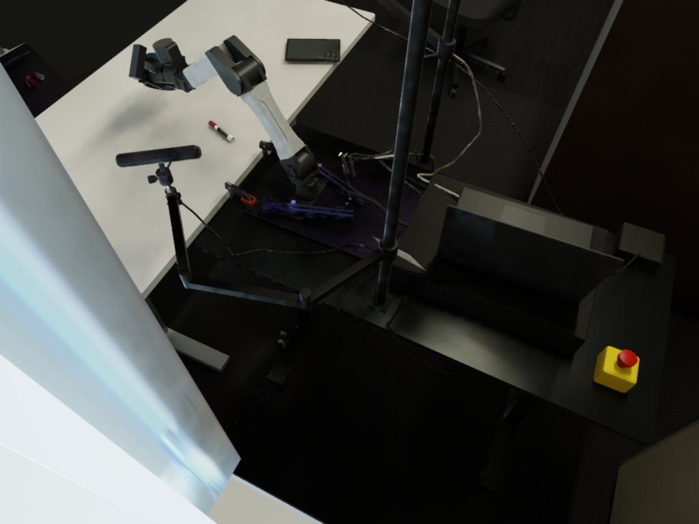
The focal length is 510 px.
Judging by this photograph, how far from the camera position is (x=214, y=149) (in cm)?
161.8

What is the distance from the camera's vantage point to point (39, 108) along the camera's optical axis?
286.7 centimetres

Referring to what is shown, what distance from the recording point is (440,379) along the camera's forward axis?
81.51 inches

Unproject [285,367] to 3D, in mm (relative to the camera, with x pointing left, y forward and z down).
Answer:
(249, 1982, 412)

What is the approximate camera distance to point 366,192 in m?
1.486

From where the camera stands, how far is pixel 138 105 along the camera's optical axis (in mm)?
1739

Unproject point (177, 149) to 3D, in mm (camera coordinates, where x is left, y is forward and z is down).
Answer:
(364, 1071, -237)

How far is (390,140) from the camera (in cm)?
289.3

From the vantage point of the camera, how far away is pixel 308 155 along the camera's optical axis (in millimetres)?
1376

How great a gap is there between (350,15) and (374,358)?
56.05 inches

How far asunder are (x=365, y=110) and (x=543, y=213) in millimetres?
1927

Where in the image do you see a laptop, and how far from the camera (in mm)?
(492,235), 1066 mm

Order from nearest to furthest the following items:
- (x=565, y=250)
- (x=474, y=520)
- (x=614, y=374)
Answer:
1. (x=565, y=250)
2. (x=614, y=374)
3. (x=474, y=520)

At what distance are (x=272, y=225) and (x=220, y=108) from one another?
0.575 meters

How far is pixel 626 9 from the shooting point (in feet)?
4.790

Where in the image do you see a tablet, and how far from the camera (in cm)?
(321, 52), 190.4 cm

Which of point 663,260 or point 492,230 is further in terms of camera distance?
point 663,260

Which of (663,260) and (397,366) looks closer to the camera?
(663,260)

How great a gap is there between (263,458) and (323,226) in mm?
986
